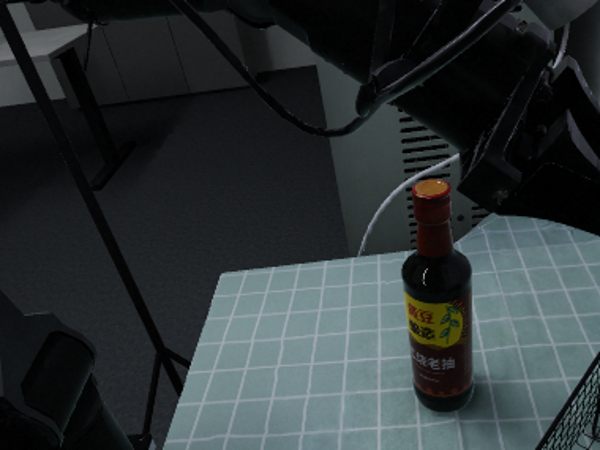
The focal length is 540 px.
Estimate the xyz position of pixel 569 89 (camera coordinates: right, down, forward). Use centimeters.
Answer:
(14.3, -7.2, 27.1)

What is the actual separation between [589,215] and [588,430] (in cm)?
33.0

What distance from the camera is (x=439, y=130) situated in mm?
264

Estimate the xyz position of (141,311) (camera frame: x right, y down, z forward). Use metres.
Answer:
(-0.344, 0.193, 1.232)

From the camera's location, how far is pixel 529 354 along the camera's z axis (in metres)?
0.561

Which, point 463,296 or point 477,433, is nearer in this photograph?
point 463,296

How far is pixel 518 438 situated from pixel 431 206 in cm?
25.2

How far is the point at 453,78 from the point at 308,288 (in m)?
0.530

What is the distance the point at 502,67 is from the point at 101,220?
99.7 cm

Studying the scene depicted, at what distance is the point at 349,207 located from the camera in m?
0.879

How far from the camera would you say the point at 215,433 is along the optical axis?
569 mm

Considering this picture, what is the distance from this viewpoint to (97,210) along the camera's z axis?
1.102 meters

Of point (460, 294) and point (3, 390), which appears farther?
point (460, 294)

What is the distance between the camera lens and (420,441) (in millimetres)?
505

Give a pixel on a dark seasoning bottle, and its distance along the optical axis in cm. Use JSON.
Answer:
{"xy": [431, 352], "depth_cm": 48.1}

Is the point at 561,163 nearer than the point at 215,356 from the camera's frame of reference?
Yes

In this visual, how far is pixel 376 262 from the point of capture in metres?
0.764

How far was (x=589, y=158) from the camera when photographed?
22.4 centimetres
